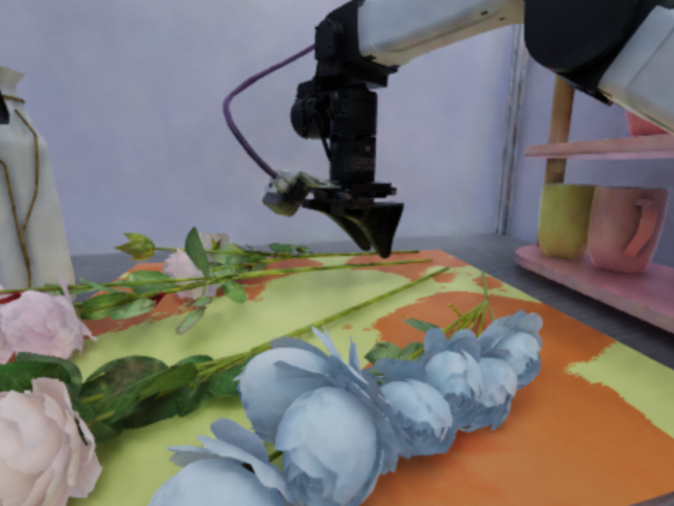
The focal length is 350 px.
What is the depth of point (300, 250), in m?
0.546
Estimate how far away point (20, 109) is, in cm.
33.9
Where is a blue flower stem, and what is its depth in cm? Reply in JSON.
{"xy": [315, 438], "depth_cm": 13.5}
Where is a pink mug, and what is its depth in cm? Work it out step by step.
Location: (613, 248)
Opposite edges: (617, 272), (633, 186)
Span in the image = sqrt((633 - 617)**2 + (272 - 186)**2) = 87 px
Actual span ~ 11.2 cm
Distance from the camera = focal length * actual span / span in the image = 350 * 11.2 / 87 = 45.1 cm
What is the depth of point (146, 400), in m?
0.205
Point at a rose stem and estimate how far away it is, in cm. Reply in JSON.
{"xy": [38, 451], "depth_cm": 14.8}
